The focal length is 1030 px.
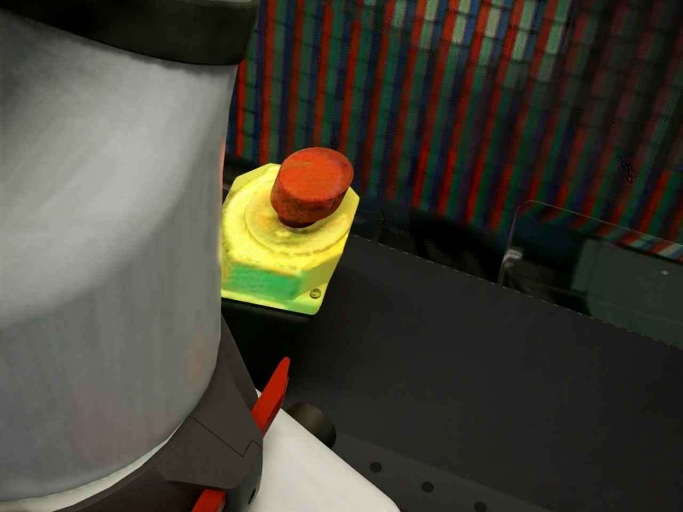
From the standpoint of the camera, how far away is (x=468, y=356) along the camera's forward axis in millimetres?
566

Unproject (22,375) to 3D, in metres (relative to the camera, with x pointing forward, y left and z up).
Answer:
(0.225, 0.070, -0.026)

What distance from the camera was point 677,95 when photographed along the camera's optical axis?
124.2 centimetres

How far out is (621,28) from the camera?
1.212 meters

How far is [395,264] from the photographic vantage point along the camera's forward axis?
24.00 inches

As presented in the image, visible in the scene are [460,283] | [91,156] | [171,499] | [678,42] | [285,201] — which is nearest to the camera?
[91,156]

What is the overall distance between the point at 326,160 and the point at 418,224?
999 millimetres

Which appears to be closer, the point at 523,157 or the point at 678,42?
the point at 678,42

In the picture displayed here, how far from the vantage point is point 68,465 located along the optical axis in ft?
0.832

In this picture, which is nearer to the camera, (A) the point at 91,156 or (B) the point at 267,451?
(A) the point at 91,156

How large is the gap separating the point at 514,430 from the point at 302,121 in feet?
3.233

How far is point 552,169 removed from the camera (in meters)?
1.372

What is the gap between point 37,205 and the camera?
20.7 cm

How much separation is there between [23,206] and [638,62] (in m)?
1.131

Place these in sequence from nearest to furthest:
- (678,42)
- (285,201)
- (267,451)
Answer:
(267,451) < (285,201) < (678,42)

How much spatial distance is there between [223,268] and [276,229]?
3.3cm

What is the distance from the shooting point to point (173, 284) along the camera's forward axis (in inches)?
9.38

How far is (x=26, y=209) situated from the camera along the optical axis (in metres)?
0.206

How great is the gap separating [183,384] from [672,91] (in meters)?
1.093

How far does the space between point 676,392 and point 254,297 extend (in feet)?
0.781

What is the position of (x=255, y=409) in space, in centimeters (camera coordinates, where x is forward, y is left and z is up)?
(29.5, 2.5, -4.4)

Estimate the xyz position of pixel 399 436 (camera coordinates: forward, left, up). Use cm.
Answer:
(52.4, -3.0, -9.2)

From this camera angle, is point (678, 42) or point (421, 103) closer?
point (678, 42)
